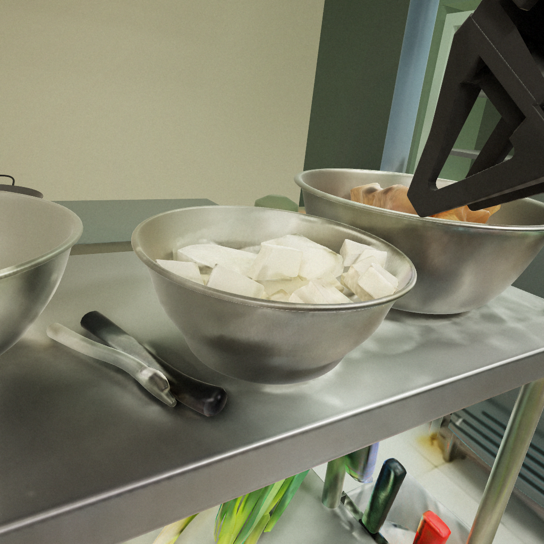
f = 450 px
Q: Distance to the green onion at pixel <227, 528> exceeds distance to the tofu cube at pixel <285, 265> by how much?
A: About 0.36 meters
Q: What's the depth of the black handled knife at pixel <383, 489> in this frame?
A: About 0.69 meters
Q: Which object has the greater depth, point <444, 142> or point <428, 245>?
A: Point <428, 245>
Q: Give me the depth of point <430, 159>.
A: About 0.20 meters
